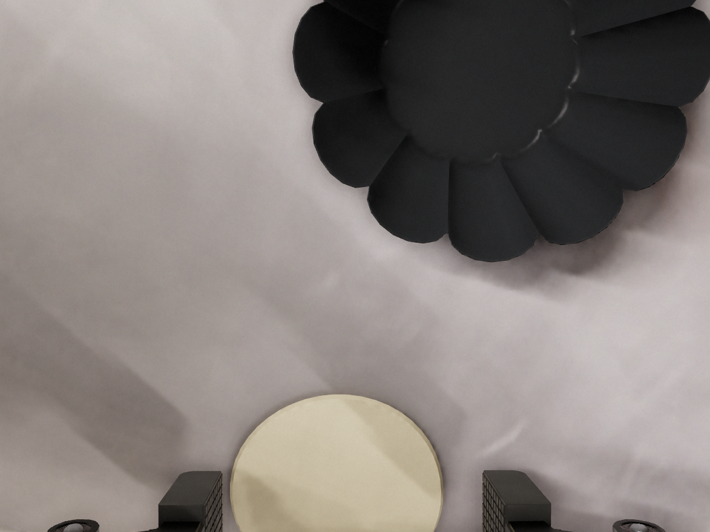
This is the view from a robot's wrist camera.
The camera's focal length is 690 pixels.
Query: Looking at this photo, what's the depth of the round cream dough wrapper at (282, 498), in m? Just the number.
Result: 0.143
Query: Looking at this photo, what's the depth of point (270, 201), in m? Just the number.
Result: 0.132
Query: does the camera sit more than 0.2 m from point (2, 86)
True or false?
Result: False.
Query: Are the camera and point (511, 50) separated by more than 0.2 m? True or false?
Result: False.
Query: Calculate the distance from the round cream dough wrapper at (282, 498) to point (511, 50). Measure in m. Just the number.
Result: 0.099
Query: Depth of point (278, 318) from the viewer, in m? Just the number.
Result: 0.137
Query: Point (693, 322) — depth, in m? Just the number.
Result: 0.139
